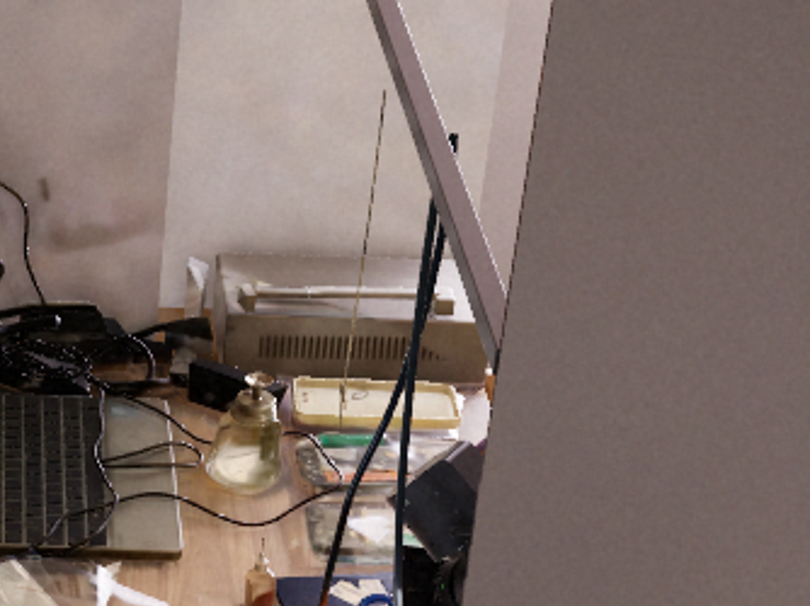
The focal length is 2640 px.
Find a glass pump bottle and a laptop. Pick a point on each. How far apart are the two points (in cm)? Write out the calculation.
Glass pump bottle: at (260, 452), depth ≈ 245.6 cm
Laptop: at (15, 444), depth ≈ 250.3 cm
Gap in the image plane ≈ 22.8 cm
Depth gap = 250.3 − 245.6 = 4.7 cm
Distance = √(gap in the image plane² + depth gap²) = √(22.8² + 4.7²) = 23.3 cm
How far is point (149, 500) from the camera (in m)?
2.43
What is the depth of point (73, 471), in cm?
246.5
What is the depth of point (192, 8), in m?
2.63
